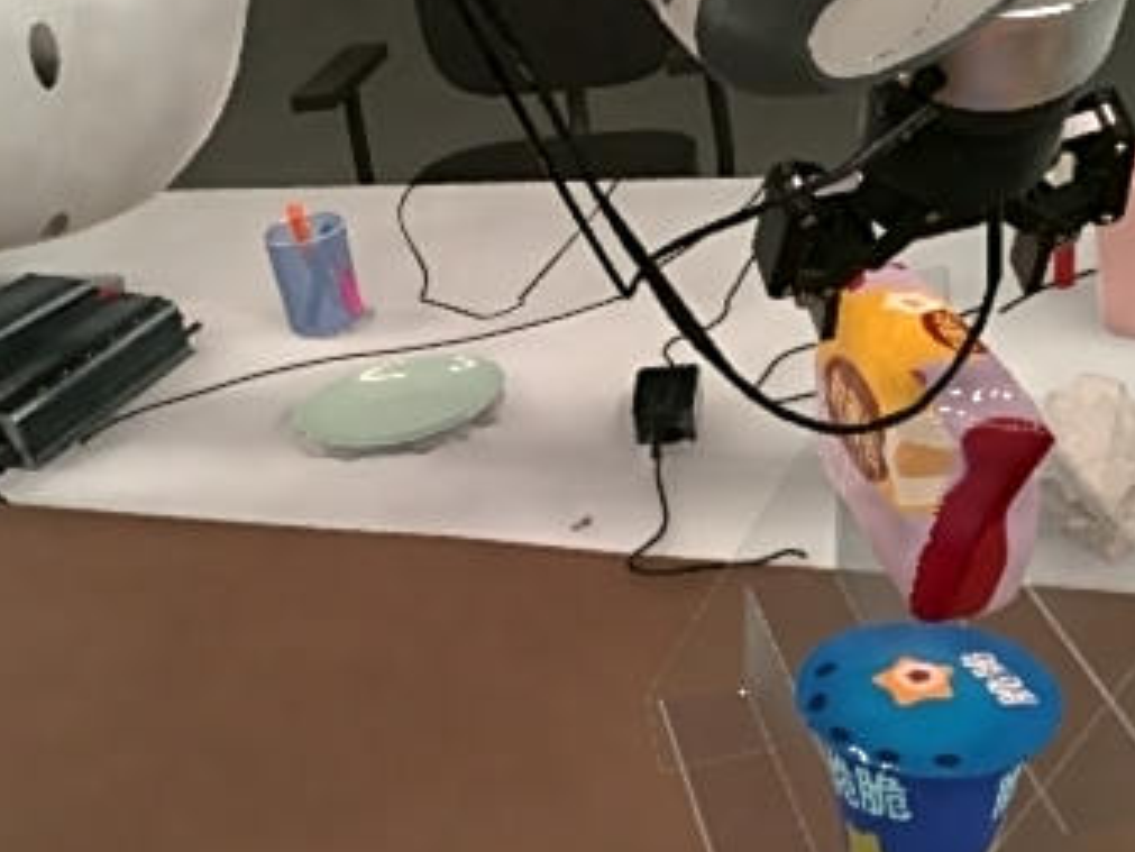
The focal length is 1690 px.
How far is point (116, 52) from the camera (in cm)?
35.4
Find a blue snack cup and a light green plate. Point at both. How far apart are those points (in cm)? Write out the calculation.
Blue snack cup: at (877, 702), depth ≈ 66.3 cm
Light green plate: at (395, 412), depth ≈ 149.6 cm
Gap in the image plane ≈ 28.9 cm
Depth gap = 149.6 − 66.3 = 83.3 cm
Total distance = √(gap in the image plane² + depth gap²) = √(28.9² + 83.3²) = 88.2 cm
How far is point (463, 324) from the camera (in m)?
1.644
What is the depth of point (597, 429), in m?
1.407
